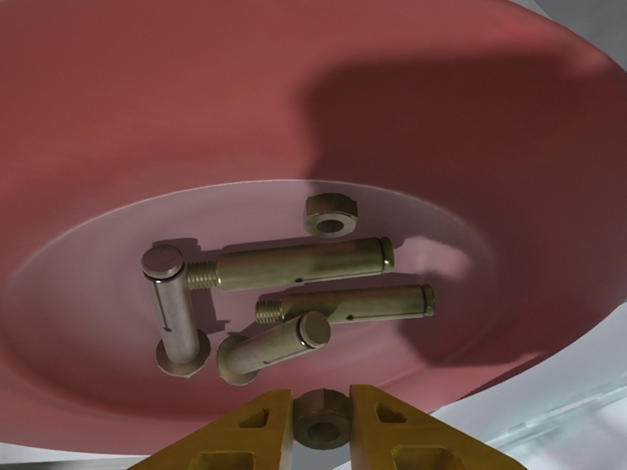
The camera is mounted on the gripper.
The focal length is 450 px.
Q: Work out which of the metal bolt near (169, 306) and point (322, 402) is closer to the camera.
A: point (322, 402)
Q: How far into the scene is the gold anchor bolt near (229, 267), counting from the camera?
A: roughly 12.5 cm
Q: Depth of the dark metal nut near (333, 421) from the viewer?
A: roughly 9.5 cm
Q: What distance separates point (427, 233) from the camera?
A: roughly 13.1 cm
Q: whether point (365, 297) is farther from the viewer than point (439, 68)
Write 1 for yes and 0 for no.
A: 1
